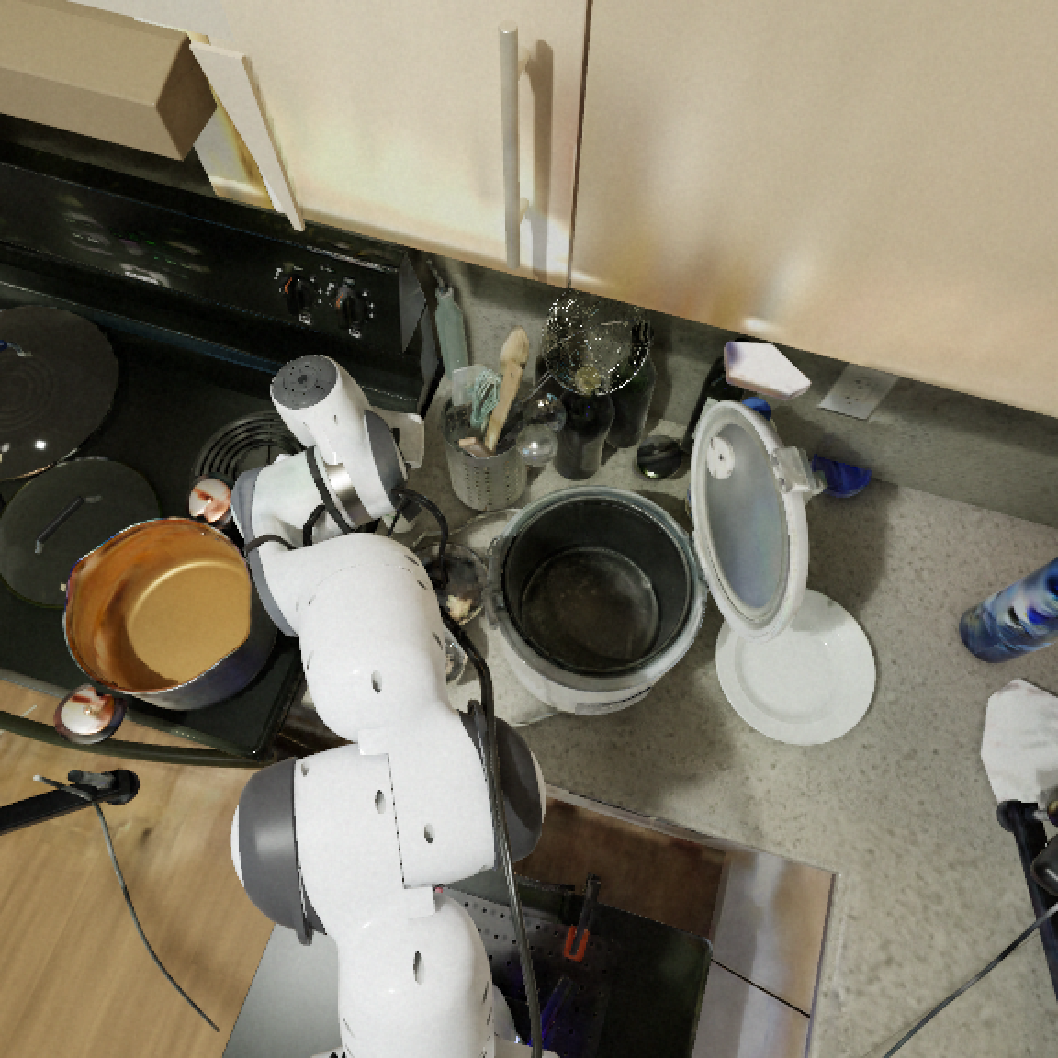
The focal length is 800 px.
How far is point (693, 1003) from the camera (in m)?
1.057
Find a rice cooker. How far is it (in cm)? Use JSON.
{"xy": [566, 583], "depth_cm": 112.9}
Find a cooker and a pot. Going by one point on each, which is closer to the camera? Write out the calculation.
Cooker: at (748, 467), depth ≈ 84.8 cm
Pot: at (169, 586), depth ≈ 113.1 cm
Compare the depths: 84.8 < 113.1
Closer to the camera: cooker
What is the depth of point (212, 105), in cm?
61.4
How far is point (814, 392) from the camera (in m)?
1.145
